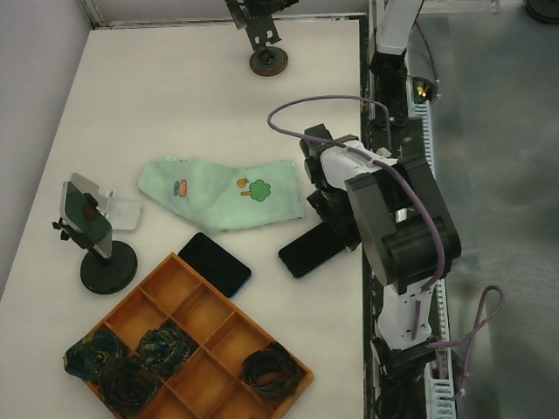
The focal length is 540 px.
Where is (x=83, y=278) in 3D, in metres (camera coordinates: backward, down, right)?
(-1.045, 0.134, -0.378)

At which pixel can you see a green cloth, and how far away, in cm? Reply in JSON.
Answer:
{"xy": [263, 185], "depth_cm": 112.1}

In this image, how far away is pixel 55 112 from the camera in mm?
1317

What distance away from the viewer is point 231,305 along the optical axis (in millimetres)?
956

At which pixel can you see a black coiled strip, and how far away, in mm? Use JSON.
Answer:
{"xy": [265, 357], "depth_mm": 914}

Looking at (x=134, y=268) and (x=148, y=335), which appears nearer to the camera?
(x=148, y=335)

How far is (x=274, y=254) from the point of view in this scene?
3.444 feet

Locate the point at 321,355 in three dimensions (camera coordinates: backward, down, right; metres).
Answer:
(-0.944, 0.255, 0.074)

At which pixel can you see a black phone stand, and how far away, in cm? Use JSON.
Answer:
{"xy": [122, 256], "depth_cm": 105.9}

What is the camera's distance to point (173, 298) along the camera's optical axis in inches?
40.15

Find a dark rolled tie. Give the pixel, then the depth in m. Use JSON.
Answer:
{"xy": [111, 388], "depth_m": 0.891}

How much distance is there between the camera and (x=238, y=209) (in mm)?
1097

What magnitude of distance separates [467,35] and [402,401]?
862 millimetres

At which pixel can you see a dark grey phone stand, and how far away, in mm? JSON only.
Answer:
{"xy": [270, 65], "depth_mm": 1282}

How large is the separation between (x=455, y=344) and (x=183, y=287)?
505mm

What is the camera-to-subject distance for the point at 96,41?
4.602 feet

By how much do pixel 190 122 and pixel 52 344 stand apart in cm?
54.9

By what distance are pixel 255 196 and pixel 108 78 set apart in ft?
1.723

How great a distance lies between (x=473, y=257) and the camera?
3.288 ft

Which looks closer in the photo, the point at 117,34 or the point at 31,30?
the point at 31,30

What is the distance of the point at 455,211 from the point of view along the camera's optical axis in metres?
1.052

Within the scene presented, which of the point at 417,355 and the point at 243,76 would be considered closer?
the point at 417,355
